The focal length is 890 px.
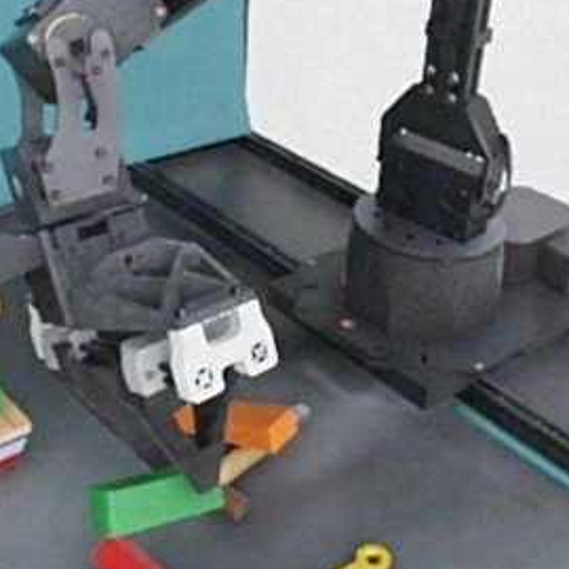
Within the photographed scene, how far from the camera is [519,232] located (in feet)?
2.53

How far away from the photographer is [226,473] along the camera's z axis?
0.59 metres

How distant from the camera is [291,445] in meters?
0.64

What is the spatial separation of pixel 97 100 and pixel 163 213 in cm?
54.7

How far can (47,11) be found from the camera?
0.39 meters

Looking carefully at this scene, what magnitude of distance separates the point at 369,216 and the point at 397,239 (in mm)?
41

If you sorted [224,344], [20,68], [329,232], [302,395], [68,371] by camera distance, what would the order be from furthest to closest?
[329,232] > [302,395] > [68,371] > [20,68] > [224,344]

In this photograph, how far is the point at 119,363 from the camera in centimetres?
39.8

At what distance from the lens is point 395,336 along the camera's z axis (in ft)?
2.29

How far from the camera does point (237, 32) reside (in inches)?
40.60

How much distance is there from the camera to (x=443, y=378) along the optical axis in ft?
2.16

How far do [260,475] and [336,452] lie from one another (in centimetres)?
6.0

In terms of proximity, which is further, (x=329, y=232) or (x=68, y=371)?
(x=329, y=232)

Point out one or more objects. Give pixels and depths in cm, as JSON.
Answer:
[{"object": "orange block", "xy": [247, 420], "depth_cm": 61.1}]

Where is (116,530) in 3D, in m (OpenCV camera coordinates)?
(-0.079, 0.116, 0.423)

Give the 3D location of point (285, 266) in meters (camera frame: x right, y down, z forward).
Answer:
(0.002, -0.016, 0.821)

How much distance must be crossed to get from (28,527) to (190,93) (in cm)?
58.6

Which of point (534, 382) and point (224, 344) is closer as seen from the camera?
point (224, 344)
